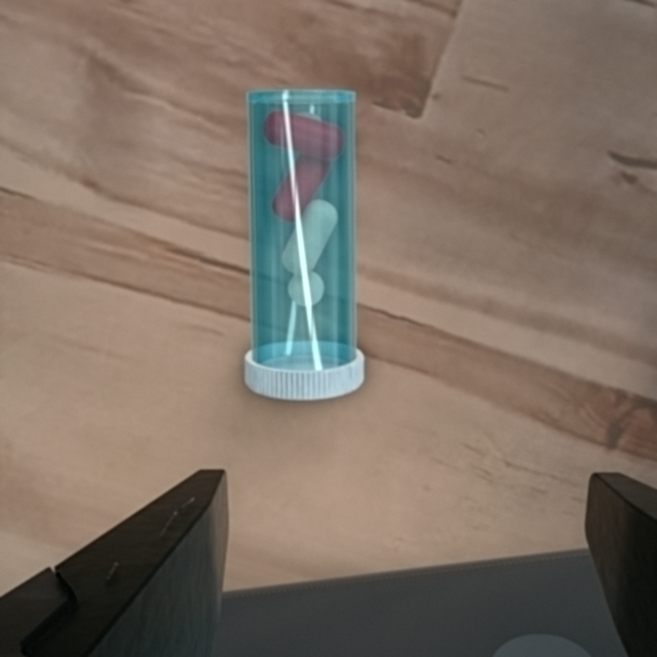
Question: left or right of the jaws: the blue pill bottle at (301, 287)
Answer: left

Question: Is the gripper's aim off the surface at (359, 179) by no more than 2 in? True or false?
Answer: true

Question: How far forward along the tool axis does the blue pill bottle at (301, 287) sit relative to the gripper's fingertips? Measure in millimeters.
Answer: about 58 mm

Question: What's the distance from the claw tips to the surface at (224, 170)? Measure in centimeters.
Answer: about 9.7 cm

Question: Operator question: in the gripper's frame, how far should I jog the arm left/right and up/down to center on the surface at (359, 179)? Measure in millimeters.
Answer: left: 3 mm, then up: 37 mm

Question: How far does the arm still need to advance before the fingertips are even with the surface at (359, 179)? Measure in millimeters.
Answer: about 83 mm

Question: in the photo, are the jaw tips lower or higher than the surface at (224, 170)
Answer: lower

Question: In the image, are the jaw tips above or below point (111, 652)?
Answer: above

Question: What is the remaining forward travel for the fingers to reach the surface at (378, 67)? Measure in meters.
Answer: about 0.083 m

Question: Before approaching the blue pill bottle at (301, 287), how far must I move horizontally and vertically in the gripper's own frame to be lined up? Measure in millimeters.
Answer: left: 16 mm, then up: 17 mm

